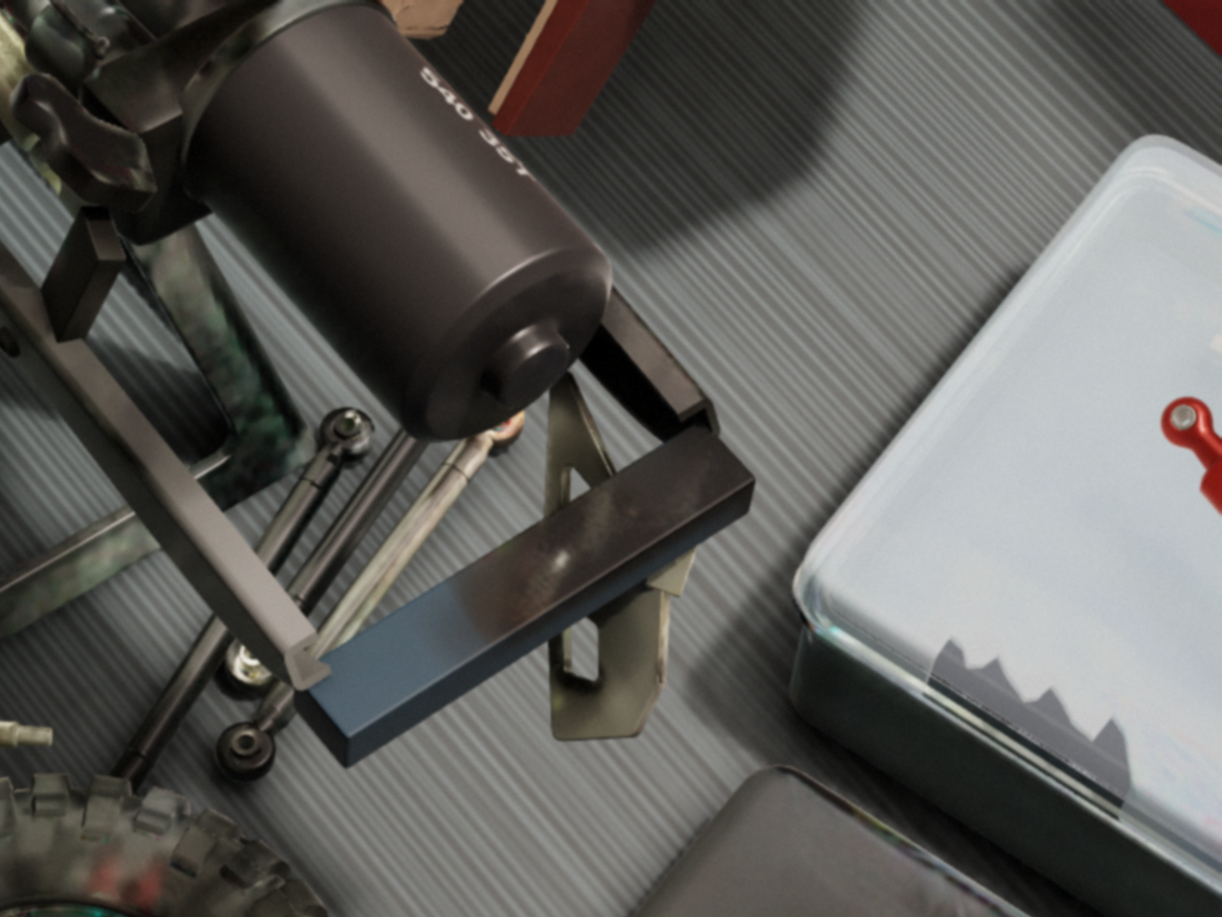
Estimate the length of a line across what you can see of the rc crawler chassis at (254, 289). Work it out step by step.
Physical size ≈ 6.7 cm
Edges: (86, 448), (460, 96)
Size in the image = √((460 − 86)² + (448 − 96)²) = 514 px
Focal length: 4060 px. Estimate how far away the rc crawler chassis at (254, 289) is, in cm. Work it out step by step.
Distance from the camera = focal length × physical size / size in the image = 4060 × 6.7 / 514 = 52.9 cm
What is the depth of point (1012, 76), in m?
0.745
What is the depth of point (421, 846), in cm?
65.5
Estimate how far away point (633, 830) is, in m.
0.658
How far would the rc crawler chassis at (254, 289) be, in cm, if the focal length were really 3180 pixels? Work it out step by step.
Distance from the camera = focal length × physical size / size in the image = 3180 × 6.7 / 514 = 41.5 cm
